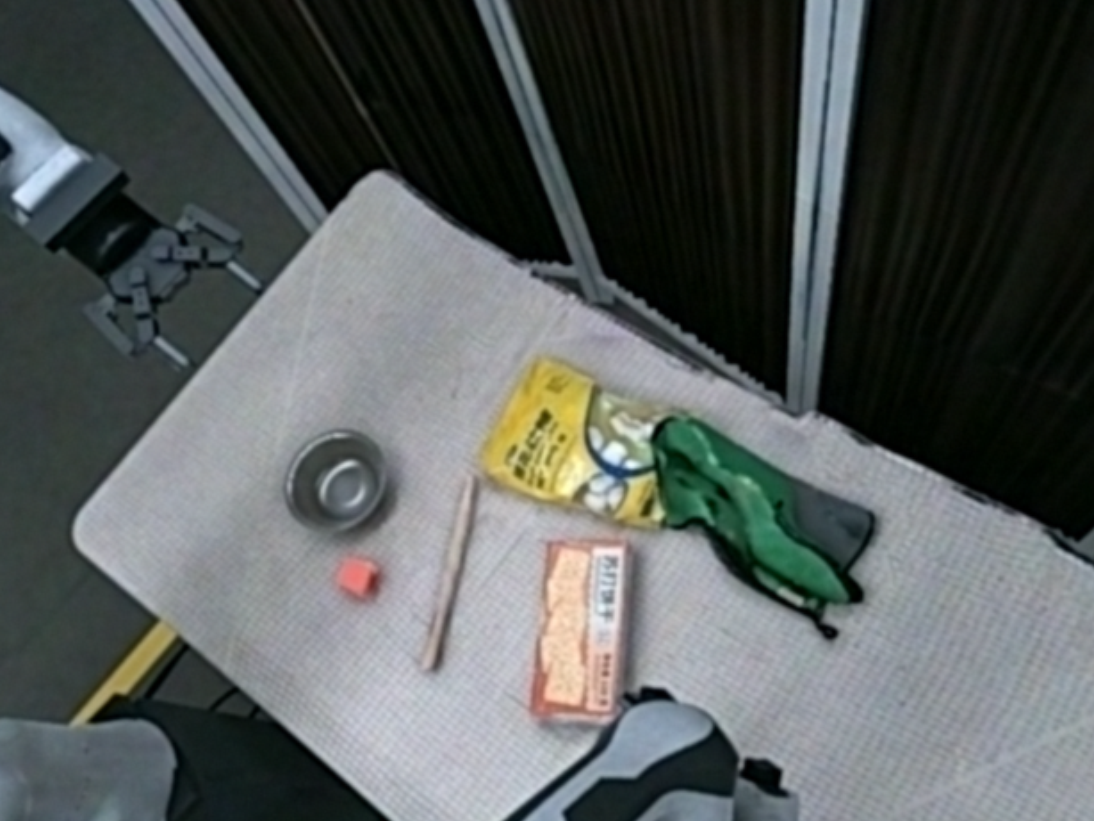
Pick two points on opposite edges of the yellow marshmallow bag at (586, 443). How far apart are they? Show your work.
Actual size ≈ 20.9 cm
Opposite edges: (502, 415), (653, 467)
Apparent size = √((653 − 502)² + (467 − 415)²) = 160 px
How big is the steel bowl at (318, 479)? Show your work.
Actual size ≈ 13.3 cm
Opposite edges: (296, 519), (374, 441)
Apparent size = √((374 − 296)² + (519 − 441)²) = 110 px
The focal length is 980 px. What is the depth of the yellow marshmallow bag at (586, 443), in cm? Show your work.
Distance from the camera = focal length × actual size / apparent size = 980 × 20.9 / 160 = 128.0 cm
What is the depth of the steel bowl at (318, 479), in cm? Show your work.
Distance from the camera = focal length × actual size / apparent size = 980 × 13.3 / 110 = 118.5 cm
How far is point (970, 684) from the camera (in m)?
1.05
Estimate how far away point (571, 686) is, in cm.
106.6
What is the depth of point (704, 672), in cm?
109.7
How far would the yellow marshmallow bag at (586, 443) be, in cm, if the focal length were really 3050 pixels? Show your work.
Distance from the camera = focal length × actual size / apparent size = 3050 × 20.9 / 160 = 398.4 cm
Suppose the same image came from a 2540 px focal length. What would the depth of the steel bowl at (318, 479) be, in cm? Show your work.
Distance from the camera = focal length × actual size / apparent size = 2540 × 13.3 / 110 = 307.1 cm
